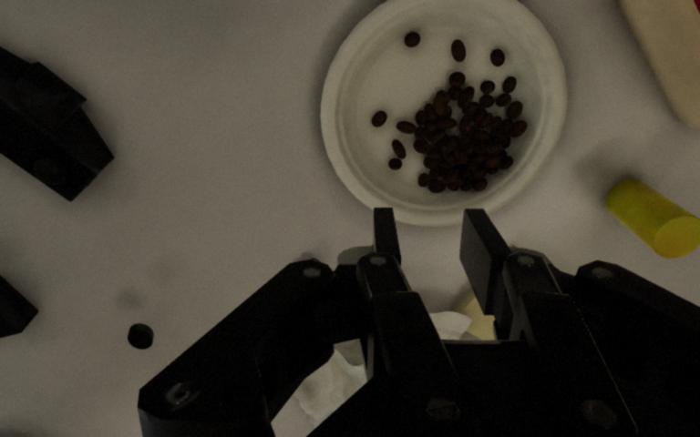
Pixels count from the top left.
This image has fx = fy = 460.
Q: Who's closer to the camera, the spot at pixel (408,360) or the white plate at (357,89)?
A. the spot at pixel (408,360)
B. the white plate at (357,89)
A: A
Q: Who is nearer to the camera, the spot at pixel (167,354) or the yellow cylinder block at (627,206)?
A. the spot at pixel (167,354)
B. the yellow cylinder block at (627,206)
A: B
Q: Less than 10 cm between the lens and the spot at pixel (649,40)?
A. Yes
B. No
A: B
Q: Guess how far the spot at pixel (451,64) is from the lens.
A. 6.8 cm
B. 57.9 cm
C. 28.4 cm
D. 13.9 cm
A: C
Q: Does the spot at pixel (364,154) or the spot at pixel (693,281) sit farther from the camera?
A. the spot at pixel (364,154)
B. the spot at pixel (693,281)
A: B
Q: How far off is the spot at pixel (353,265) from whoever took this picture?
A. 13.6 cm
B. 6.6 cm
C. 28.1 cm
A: A
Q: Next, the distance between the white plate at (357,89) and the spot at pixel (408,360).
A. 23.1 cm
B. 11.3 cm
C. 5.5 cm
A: A
